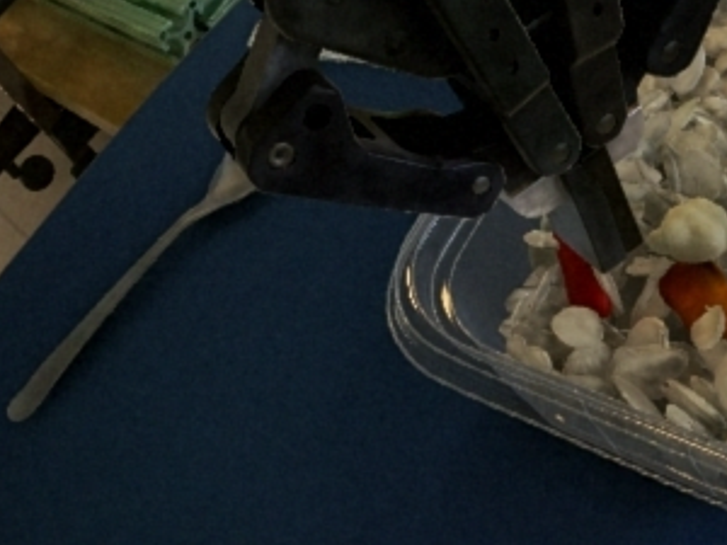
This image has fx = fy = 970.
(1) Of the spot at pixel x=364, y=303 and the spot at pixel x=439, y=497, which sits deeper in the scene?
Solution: spot at pixel x=364, y=303
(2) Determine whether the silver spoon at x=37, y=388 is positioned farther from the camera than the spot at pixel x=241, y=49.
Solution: nope
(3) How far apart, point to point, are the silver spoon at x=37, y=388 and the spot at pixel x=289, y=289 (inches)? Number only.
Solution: 4.4
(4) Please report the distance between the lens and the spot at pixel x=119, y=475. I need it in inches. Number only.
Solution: 13.7
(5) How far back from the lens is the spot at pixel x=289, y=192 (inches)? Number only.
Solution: 7.3
